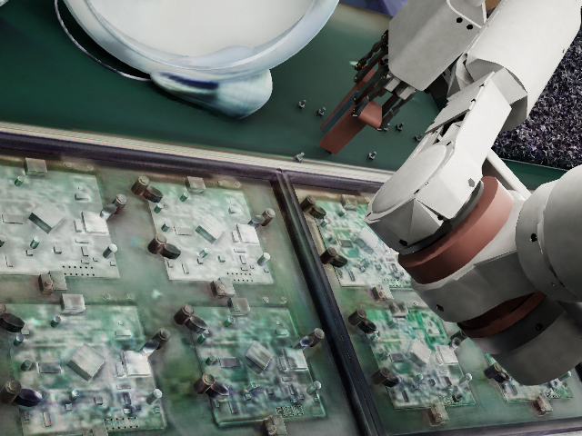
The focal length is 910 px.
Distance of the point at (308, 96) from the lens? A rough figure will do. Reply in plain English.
Around 95 centimeters.
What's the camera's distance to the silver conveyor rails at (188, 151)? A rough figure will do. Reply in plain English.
Maybe 79 centimeters.
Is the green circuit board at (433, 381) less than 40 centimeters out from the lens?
No.
